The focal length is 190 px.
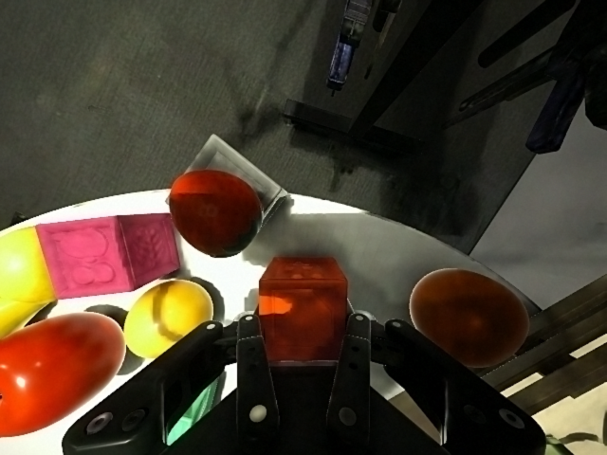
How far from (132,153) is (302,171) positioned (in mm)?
785

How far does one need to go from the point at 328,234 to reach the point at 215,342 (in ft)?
0.391

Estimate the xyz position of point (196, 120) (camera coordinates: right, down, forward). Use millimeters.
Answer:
(-483, -483, 864)

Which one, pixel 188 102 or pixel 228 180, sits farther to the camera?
pixel 188 102

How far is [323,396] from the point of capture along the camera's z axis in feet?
0.218

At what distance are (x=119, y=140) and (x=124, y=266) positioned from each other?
1.115m

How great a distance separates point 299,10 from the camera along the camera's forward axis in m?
0.817

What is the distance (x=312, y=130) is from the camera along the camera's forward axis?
873 millimetres

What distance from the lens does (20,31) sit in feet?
2.680

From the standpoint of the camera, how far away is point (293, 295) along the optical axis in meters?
0.116

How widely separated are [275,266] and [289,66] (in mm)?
1016

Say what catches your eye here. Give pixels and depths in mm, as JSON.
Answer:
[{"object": "small red fruit", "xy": [218, 226], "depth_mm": 85}, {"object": "pink block", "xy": [89, 247], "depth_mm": 129}, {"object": "orange ball", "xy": [454, 323], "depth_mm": 128}]

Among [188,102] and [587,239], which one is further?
[188,102]

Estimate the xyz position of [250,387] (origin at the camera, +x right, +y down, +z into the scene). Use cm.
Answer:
(-1.7, 5.3, 6.3)

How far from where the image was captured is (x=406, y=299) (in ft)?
0.617

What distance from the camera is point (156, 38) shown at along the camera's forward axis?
0.824m

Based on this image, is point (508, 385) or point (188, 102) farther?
point (188, 102)

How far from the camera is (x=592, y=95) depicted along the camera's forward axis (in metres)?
0.172
